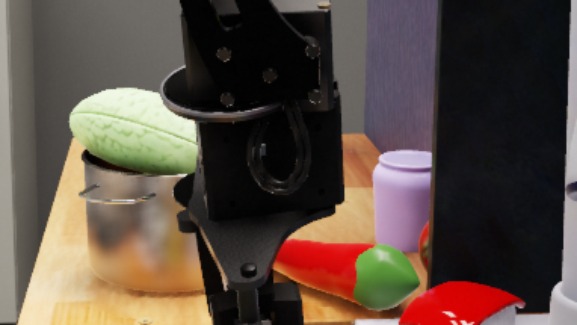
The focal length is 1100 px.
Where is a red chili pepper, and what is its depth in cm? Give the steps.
Pixel: (354, 263)
Endpoints: (338, 296), (358, 243)
Apparent size = √((358 − 338)² + (296 − 243)²) = 57 px
True size ≈ 2.9 cm
Distance from the camera = focal length × true size ÷ apparent size = 1100 × 2.9 ÷ 57 = 56.0 cm
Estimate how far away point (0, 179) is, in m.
2.254
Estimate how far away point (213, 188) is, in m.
0.361
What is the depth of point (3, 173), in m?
2.253
